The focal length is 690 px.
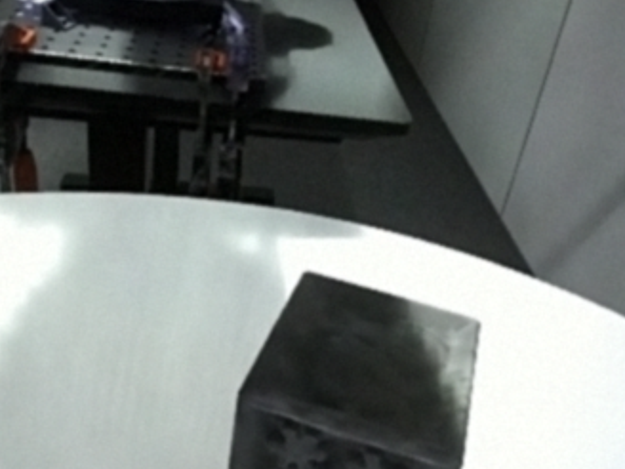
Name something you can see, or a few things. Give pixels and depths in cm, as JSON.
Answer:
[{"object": "grey toy block", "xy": [370, 384], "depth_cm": 17.3}]

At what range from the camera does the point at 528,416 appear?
1.292ft

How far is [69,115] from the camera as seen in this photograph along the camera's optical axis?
742mm

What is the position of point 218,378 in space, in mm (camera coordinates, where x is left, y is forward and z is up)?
(52, 388, -79)

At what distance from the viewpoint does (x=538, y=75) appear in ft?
6.21

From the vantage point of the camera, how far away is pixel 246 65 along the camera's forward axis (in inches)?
24.48

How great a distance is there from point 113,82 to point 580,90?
1.33 metres

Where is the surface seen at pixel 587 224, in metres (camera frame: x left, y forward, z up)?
(-0.650, 1.597, 0.025)

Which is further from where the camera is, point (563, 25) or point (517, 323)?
point (563, 25)

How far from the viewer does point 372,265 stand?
49.8cm

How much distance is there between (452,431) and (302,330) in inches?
1.92

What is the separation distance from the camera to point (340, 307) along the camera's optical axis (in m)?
0.20

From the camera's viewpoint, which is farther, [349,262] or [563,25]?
[563,25]

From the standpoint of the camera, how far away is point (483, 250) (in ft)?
6.37

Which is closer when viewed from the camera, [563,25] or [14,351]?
[14,351]

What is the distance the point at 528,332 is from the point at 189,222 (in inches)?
9.94

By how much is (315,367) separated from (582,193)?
5.239 ft

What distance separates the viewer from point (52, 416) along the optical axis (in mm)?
353
